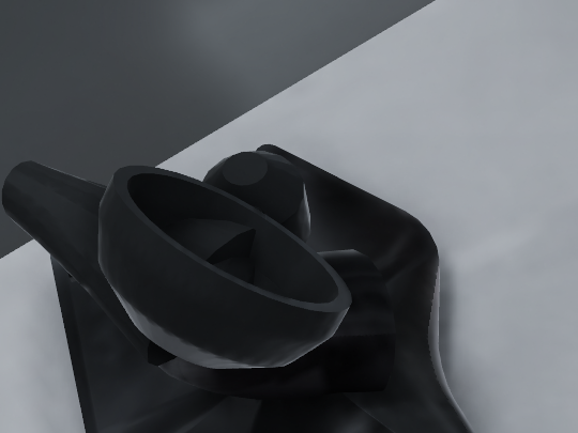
depth at the black scanner stand near [308, 290]: 46.7 centimetres
pixel [170, 33] z distance from camera: 172.5 centimetres
pixel [154, 76] vs pixel [257, 183] farther: pixel [154, 76]
